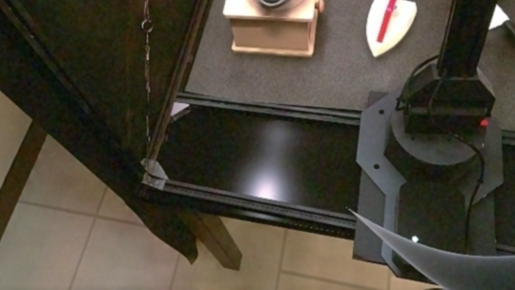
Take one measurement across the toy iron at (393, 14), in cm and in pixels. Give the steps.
Actual size ≈ 10.3 cm
Endpoints: (366, 34), (413, 2)
Size in pixels = √((413 − 366)² + (34 − 2)²) = 57 px
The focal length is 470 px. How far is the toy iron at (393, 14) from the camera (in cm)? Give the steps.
Depth = focal length × actual size ÷ size in pixels = 470 × 10.3 ÷ 57 = 84.9 cm
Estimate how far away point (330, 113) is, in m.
0.771
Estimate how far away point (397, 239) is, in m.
0.447
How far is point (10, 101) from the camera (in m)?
1.538
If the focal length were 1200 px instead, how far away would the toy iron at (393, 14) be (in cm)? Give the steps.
Depth = focal length × actual size ÷ size in pixels = 1200 × 10.3 ÷ 57 = 216.8 cm
